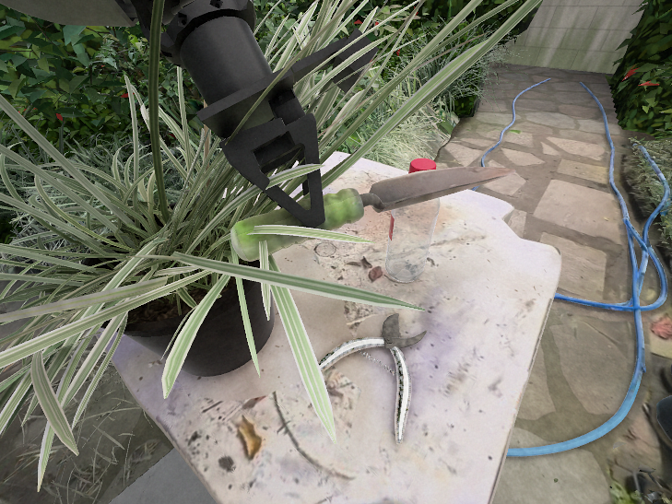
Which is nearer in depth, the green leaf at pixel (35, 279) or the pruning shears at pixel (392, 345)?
the green leaf
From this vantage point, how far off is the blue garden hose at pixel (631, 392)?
95.2 cm
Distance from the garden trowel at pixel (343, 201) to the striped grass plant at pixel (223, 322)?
17.2 cm
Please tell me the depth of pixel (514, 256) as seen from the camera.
50.0 cm
